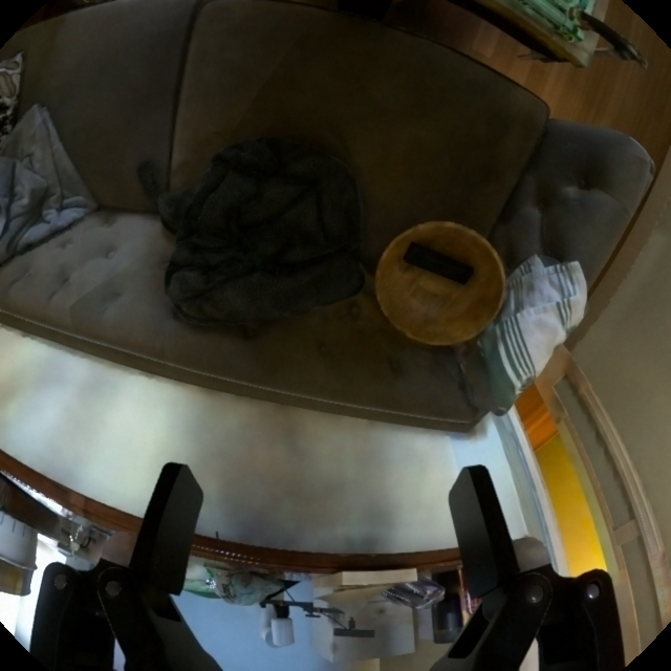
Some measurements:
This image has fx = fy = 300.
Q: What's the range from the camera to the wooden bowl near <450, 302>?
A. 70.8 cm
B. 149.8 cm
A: A
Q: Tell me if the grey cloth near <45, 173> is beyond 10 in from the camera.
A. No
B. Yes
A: B
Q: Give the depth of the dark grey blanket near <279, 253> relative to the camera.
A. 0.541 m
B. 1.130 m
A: A
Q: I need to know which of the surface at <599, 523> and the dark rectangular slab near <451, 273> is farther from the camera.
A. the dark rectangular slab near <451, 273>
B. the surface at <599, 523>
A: B
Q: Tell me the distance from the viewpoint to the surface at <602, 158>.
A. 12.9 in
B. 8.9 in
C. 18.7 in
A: A
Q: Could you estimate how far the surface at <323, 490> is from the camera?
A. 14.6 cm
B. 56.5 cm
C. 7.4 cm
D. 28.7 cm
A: B
